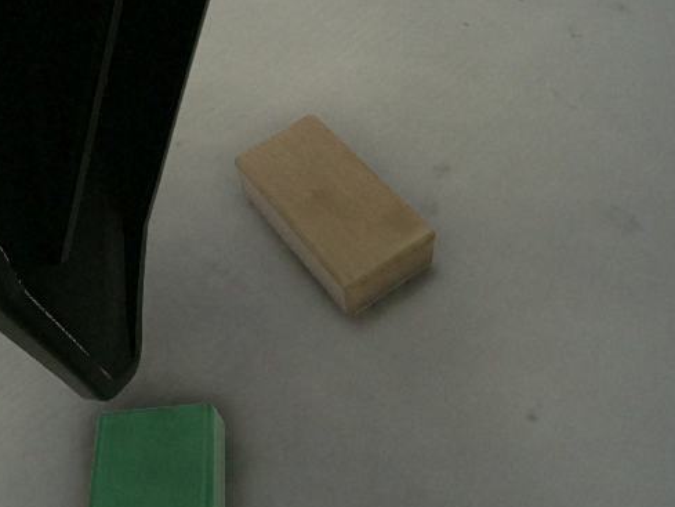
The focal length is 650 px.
Quick one: depth of the point at column 576, row 469?

~16.3 cm

Q: distance between the point at column 372, row 29 and the point at column 496, row 348?

~13.9 cm

What's the camera depth reading for the point at column 515, row 369?

~17.8 cm

